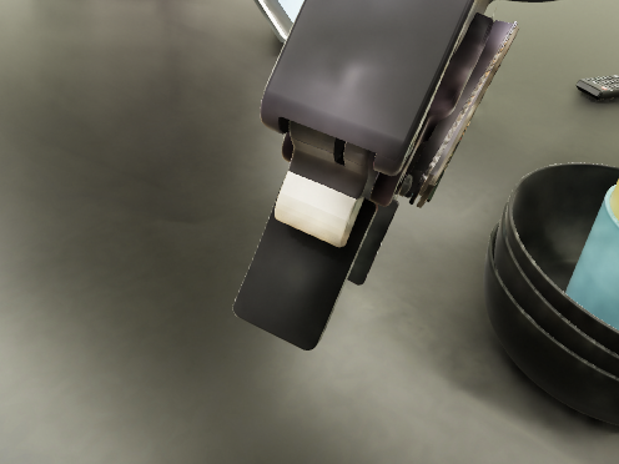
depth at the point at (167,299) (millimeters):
366
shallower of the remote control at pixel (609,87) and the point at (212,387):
point at (212,387)
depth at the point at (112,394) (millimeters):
306
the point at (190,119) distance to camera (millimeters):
563
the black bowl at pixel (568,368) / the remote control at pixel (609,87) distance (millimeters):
622
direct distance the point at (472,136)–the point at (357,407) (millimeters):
404
